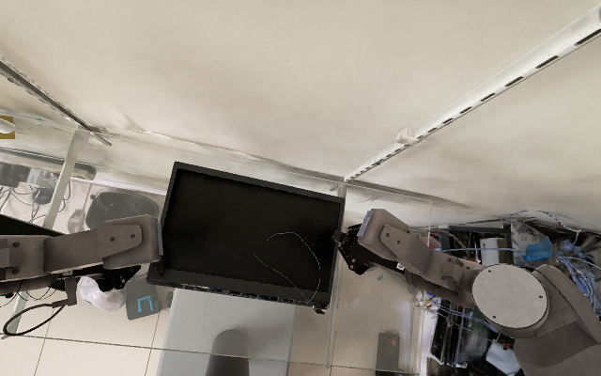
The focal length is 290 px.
In this picture, how far from the camera is the black screen at (249, 226)? Reply in plain English. About 547 mm.
How far is the point at (295, 263) from where the picture was taken? Reply in plain English. The point at (295, 263) sits about 554 mm away.
How far off is the point at (49, 100) from whoever took this picture? Reply in plain English. 434 mm, roughly.
So how far away from us is the point at (136, 372) in this picture? Reply in plain English. I'd say 1224 mm.
For the point at (551, 242) and the point at (59, 104), which is farther from the camera? Reply in plain English. The point at (551, 242) is deeper.
Say the depth of the point at (167, 244). Reply in plain English. Its depth is about 514 mm.
Depth estimate for the point at (178, 162), please. Reply in plain English. Depth: 520 mm.
Checking: how far is the point at (295, 263) from the black screen at (249, 226)? Reply in plain English. roughly 113 mm
